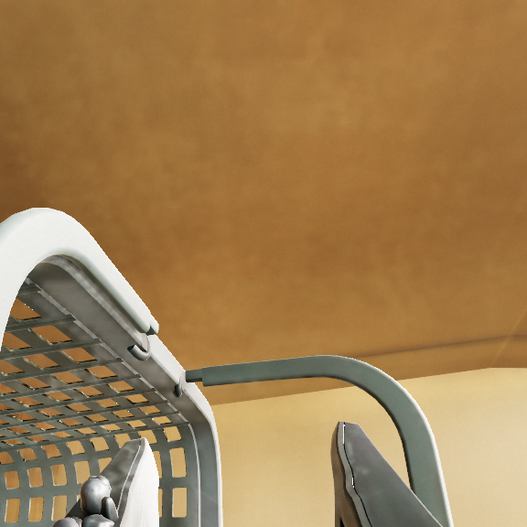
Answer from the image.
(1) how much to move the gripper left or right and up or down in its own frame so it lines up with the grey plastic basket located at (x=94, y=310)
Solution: The sideways and vertical offset from the gripper's axis to the grey plastic basket located at (x=94, y=310) is 2.7 inches to the left and 2.4 inches down.
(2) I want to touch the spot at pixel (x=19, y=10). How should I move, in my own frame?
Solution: About 4.2 inches to the left, 2.8 inches up and 8.8 inches forward.
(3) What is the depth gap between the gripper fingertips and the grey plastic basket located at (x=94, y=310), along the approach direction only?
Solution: It's 6.0 inches.
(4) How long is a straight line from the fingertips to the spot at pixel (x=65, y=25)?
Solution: 10.0 inches away.
